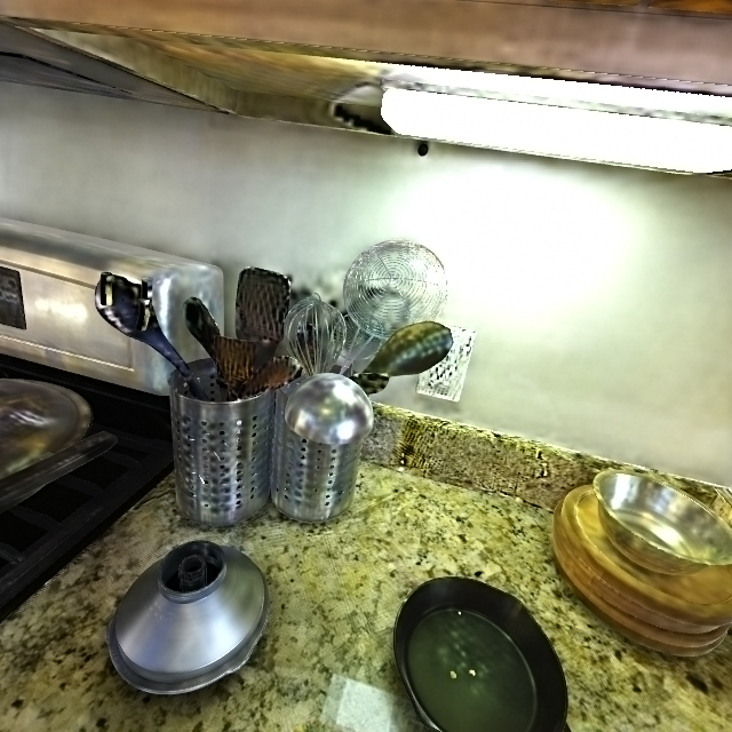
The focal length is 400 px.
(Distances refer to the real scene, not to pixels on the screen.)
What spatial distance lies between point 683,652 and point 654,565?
104mm

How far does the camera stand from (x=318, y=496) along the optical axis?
1.659 ft

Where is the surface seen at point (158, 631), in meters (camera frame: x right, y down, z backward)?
(-0.169, 0.217, -0.326)

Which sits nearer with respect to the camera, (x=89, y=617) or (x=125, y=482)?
(x=89, y=617)

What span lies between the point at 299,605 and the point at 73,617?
213mm

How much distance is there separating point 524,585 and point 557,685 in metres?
0.13

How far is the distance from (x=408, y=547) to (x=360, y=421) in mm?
243

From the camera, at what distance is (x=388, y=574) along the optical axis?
0.47 meters

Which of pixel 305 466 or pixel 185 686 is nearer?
pixel 185 686

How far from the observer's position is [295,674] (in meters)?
0.36

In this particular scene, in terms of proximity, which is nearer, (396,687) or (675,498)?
(396,687)

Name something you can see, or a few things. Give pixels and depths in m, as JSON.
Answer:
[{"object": "silver ladle", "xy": [337, 408], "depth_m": 0.355}, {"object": "silver utensil holder", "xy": [216, 511], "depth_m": 0.487}, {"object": "small black frying pan", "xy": [478, 644], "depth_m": 0.407}, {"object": "stove grate", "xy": [16, 570], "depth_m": 0.393}, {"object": "wooden spatula", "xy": [236, 367], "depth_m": 0.467}, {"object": "dark pasta server", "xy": [137, 312], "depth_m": 0.435}]

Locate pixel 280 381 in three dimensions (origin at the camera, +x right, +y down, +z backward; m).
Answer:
(-0.090, 0.016, -0.424)

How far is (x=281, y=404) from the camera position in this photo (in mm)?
477

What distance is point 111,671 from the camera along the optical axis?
1.137ft

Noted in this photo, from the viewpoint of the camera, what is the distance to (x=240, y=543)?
48.4 cm

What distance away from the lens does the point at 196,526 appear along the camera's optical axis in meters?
0.50

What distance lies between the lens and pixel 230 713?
0.33 m
